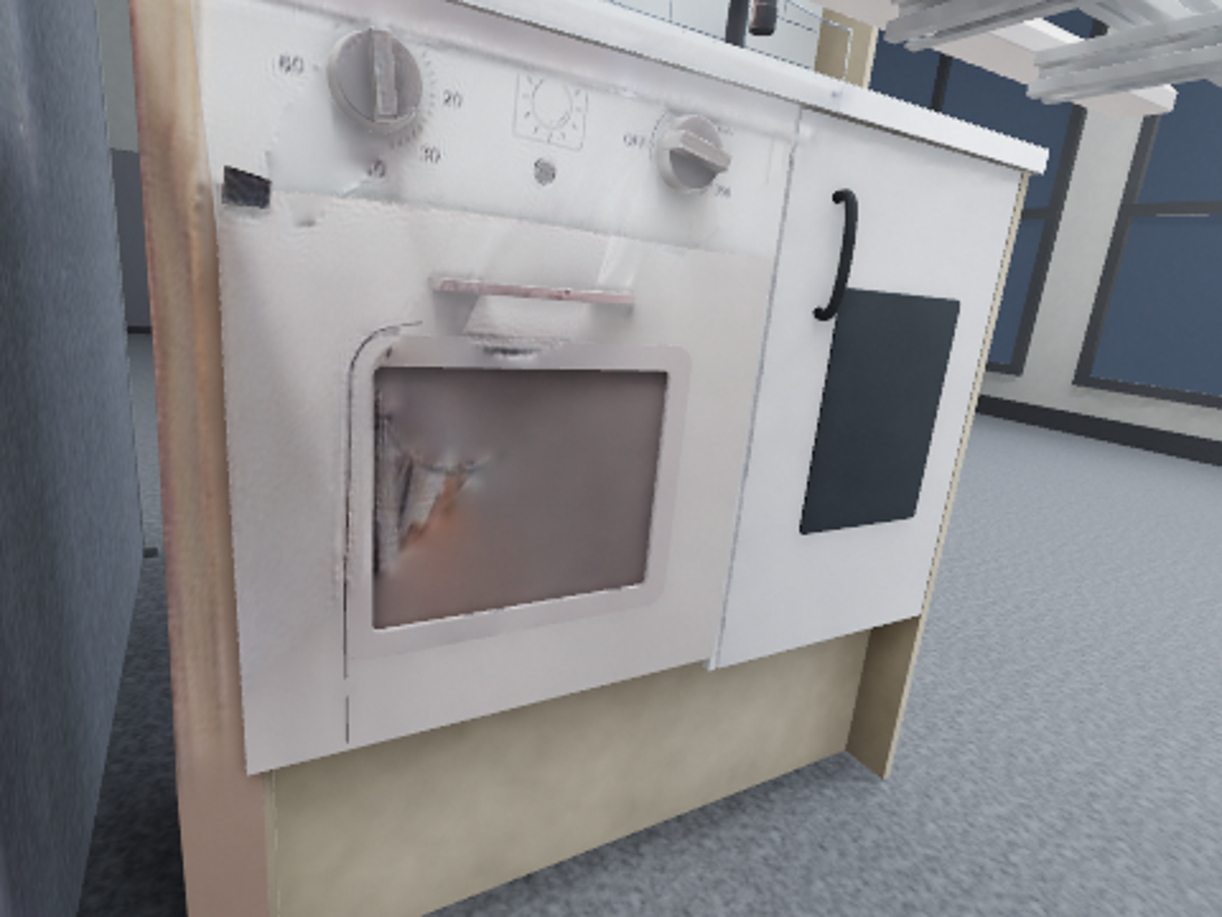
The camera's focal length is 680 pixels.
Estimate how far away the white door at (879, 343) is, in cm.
56.7
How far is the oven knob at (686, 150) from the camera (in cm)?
39.0
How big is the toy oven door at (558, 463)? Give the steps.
Physical span ~ 32.7 cm
Opposite edges: (229, 479), (743, 455)
Apparent span = sqrt((743 - 229)**2 + (479 - 455)**2) = 515 px
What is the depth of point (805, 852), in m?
0.633
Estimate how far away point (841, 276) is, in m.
0.478
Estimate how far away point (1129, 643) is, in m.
1.114
